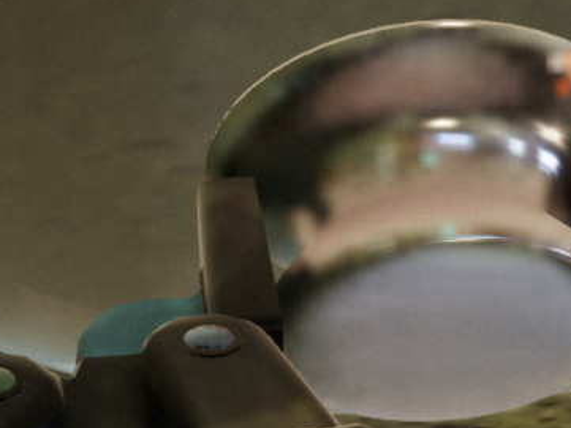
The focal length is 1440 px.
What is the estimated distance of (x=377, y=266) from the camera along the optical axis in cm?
14.0

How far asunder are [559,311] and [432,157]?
0.02m

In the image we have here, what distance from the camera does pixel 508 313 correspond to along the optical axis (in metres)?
0.15

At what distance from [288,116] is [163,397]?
0.05m

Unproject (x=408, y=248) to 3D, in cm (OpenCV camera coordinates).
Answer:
(1.2, 0.3, 13.9)

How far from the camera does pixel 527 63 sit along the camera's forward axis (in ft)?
0.49

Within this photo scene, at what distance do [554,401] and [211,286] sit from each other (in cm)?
30.1

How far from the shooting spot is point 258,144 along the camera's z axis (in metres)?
0.16

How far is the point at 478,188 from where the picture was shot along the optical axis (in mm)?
148

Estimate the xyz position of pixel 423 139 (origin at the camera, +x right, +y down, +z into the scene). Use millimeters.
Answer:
(14, -8, 151)

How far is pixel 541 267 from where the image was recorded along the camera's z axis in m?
0.14

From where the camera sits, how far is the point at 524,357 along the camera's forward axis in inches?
6.11

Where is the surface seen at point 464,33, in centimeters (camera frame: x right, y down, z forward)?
(1.8, -1.8, 14.7)

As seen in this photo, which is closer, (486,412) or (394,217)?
(394,217)

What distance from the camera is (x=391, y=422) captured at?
42.4cm

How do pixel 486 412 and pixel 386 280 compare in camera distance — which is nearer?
pixel 386 280

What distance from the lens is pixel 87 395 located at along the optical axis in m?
0.12
